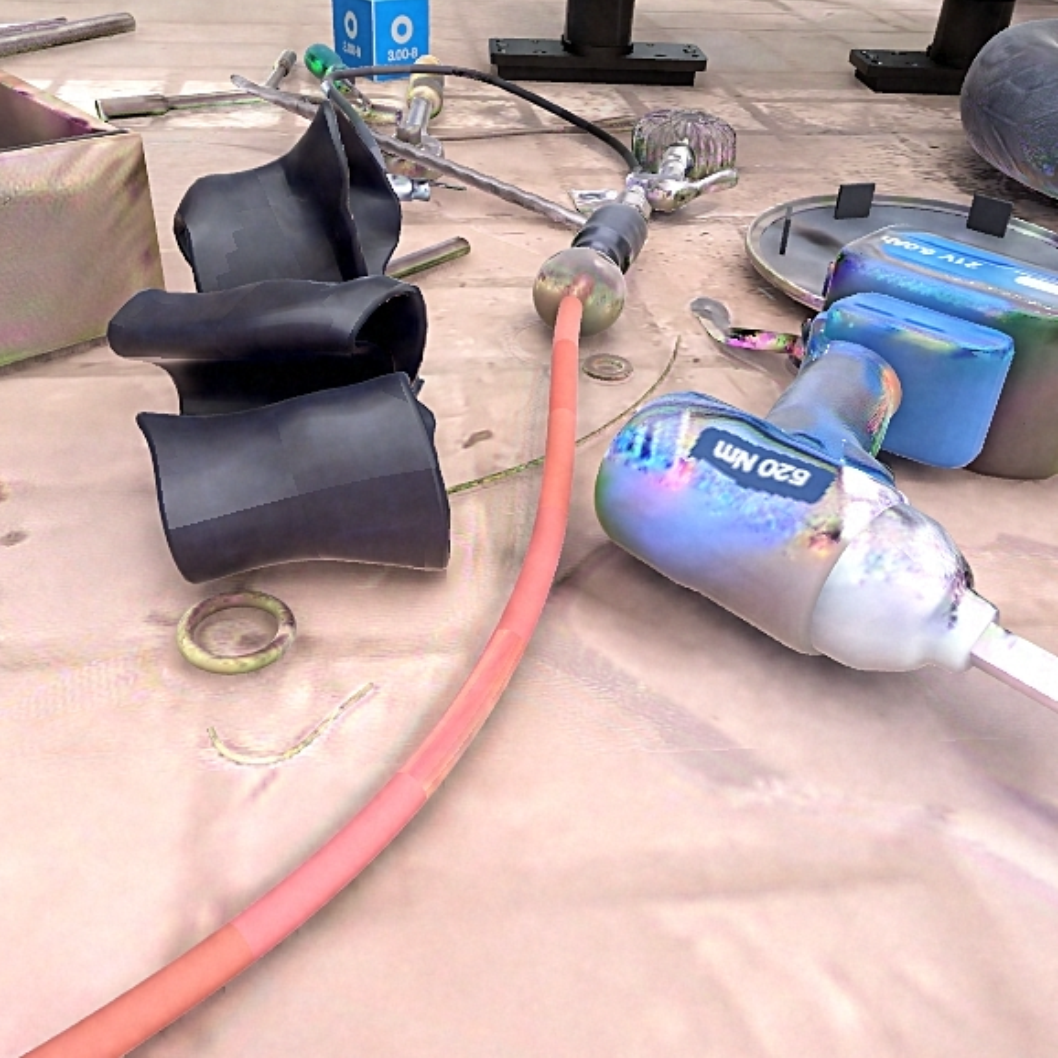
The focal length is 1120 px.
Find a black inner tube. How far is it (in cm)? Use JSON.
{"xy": [264, 449], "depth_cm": 37.4}
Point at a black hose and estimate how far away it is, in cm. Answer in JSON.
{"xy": [398, 182], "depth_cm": 69.7}
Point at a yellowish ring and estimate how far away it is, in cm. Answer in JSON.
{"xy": [196, 652], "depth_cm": 36.2}
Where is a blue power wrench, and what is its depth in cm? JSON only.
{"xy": [729, 522], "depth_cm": 35.8}
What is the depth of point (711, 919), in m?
0.293
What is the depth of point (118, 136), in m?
0.522
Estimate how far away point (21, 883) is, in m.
0.295
